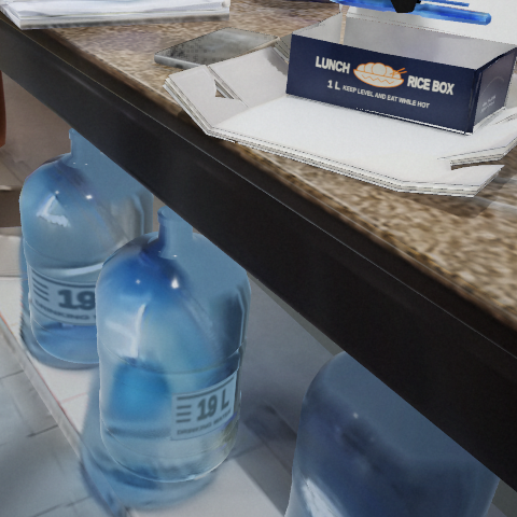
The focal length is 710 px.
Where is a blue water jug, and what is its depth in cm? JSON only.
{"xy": [183, 423], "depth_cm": 120.3}
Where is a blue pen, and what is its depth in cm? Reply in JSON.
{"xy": [424, 9], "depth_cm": 60.6}
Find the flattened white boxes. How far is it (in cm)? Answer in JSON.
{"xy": [358, 138], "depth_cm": 58.9}
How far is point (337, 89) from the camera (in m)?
0.655
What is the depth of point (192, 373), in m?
1.151
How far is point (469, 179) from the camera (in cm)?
50.0
